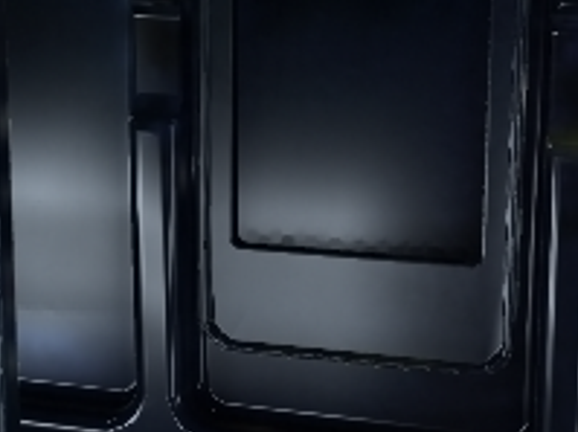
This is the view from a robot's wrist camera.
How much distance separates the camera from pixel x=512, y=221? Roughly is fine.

Looks like 21 cm.

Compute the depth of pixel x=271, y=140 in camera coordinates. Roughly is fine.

Its depth is about 23 cm.

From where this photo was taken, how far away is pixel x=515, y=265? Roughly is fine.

Roughly 22 cm.

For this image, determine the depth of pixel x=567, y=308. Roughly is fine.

About 21 cm from the camera.

